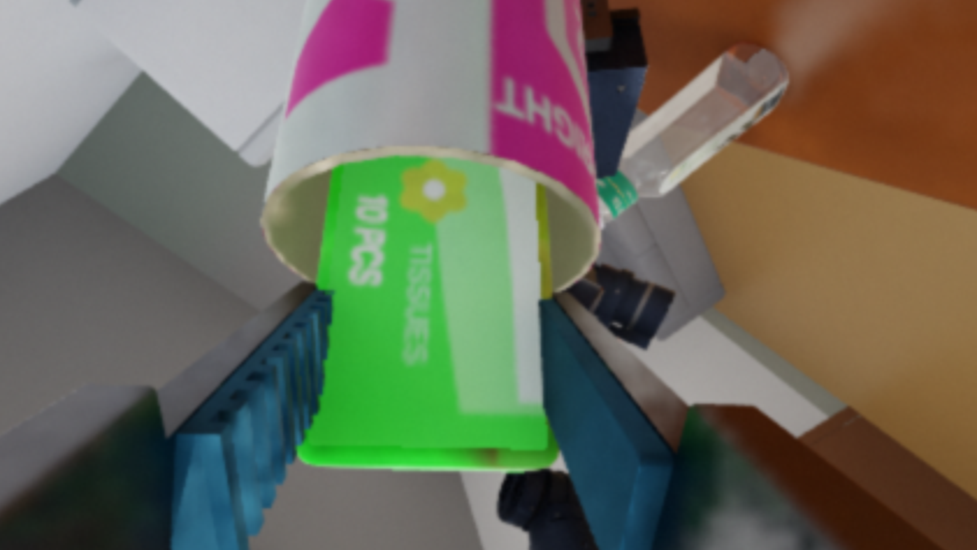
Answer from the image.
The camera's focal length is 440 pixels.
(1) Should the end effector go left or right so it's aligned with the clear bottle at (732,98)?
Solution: Right.
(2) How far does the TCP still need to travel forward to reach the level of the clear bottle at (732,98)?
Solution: 0.337 m.
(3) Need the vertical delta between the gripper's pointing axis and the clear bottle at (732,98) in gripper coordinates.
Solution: 0.079 m up.
